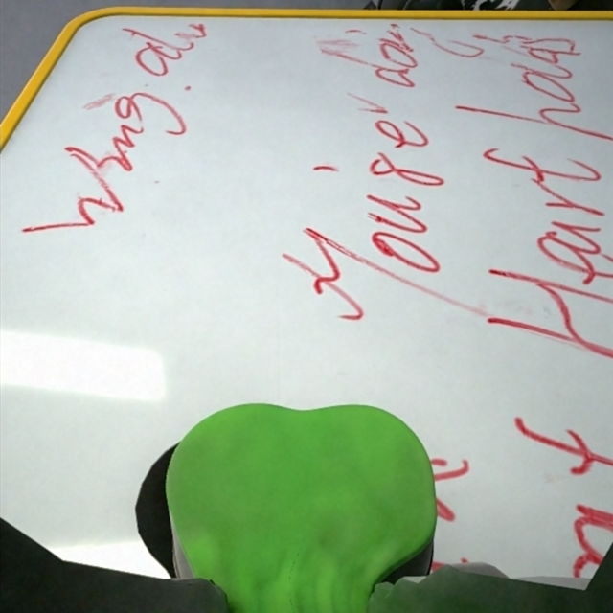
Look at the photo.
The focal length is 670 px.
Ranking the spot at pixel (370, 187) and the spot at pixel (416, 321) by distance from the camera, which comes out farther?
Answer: The spot at pixel (370, 187)
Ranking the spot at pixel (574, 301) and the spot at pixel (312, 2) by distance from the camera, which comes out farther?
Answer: The spot at pixel (312, 2)
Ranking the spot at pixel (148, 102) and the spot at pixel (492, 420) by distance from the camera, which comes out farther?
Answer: The spot at pixel (148, 102)
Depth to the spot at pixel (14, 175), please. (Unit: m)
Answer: Approximately 0.239 metres
